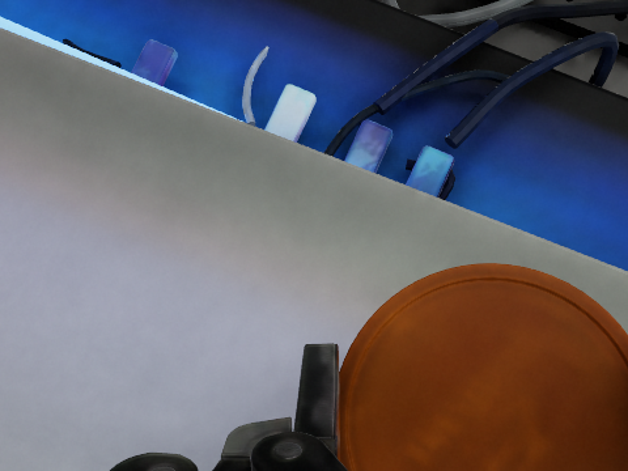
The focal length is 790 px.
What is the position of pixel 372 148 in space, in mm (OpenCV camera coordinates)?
(21, -31, 280)

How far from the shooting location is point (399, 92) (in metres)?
0.281

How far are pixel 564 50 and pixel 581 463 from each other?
16.5cm

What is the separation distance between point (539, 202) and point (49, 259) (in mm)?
170

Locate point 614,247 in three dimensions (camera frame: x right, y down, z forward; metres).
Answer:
(0.106, 0.004, 0.281)

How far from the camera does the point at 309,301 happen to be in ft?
0.782

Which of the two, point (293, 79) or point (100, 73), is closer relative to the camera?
point (100, 73)

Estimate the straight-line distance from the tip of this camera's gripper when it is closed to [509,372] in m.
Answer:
0.006

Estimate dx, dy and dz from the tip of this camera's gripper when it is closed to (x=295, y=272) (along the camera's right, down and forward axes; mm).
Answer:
(-43, -18, 72)

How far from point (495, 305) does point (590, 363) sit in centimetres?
2.2

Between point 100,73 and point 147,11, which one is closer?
point 100,73

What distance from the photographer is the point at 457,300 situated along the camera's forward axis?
0.542ft

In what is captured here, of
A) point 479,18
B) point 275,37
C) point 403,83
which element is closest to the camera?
point 403,83

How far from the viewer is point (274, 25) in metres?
0.305

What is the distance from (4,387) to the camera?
0.790 ft

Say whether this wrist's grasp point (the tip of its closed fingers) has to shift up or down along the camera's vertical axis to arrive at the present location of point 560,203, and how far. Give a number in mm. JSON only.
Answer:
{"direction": "up", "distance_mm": 41}

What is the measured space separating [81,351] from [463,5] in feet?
0.859

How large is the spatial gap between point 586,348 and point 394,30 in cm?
17.3

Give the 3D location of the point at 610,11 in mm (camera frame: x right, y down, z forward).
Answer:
(127, -96, 341)

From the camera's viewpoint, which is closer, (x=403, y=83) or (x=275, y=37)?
(x=403, y=83)

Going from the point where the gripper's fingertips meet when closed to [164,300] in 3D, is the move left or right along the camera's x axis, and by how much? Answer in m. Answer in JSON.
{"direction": "left", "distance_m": 0.083}

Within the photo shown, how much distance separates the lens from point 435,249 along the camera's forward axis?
0.781 ft

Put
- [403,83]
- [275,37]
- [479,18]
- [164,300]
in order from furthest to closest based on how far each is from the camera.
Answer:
[479,18] → [275,37] → [403,83] → [164,300]

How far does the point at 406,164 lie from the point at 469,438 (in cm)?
14.7

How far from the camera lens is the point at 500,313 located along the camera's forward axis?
16.4 centimetres

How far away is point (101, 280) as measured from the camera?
244 millimetres

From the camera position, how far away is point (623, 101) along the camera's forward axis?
0.289 metres
